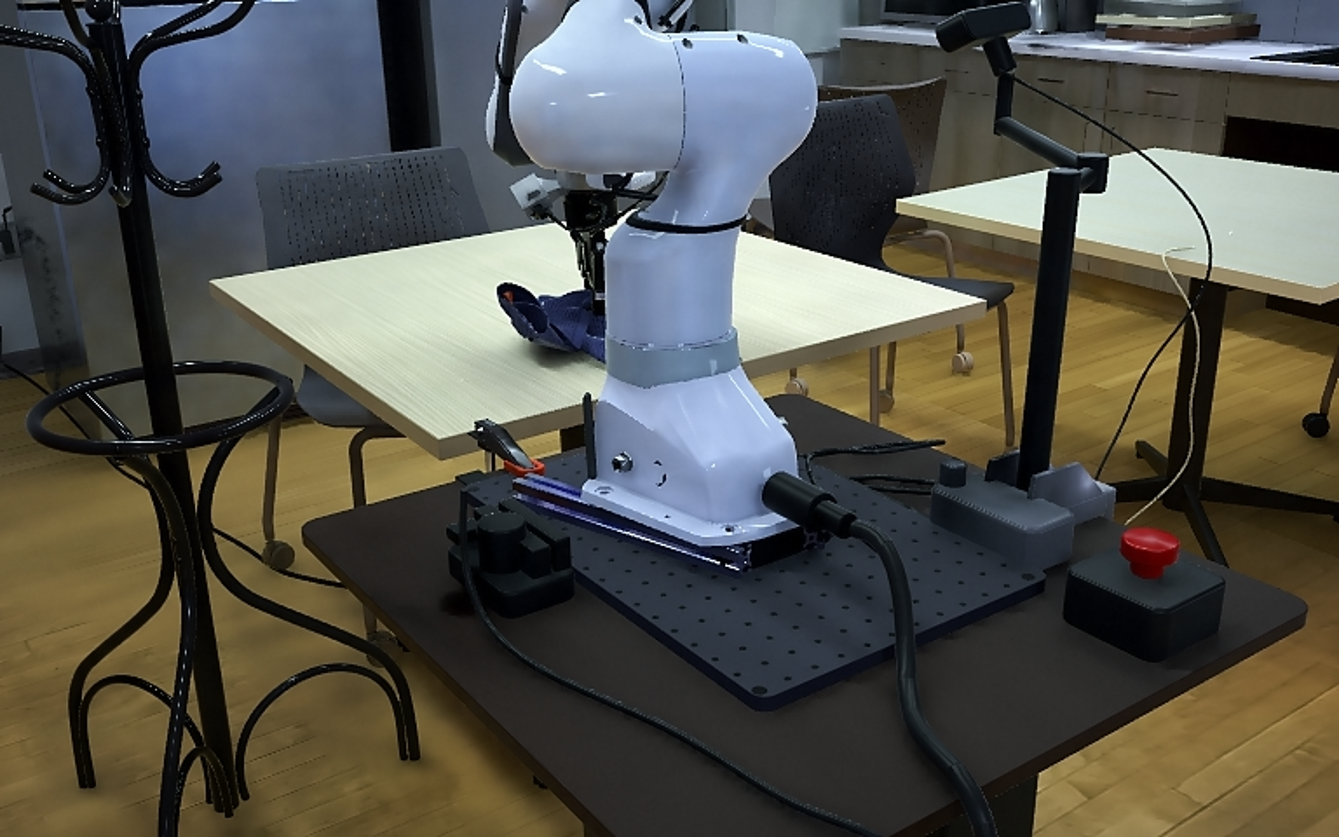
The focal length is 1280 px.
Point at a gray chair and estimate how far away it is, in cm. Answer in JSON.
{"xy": [464, 185], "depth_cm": 257.6}
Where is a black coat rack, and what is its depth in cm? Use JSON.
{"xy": [229, 782], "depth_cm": 186.7}
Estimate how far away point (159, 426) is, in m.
1.664
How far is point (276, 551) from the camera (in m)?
2.643
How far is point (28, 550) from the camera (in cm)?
277.6
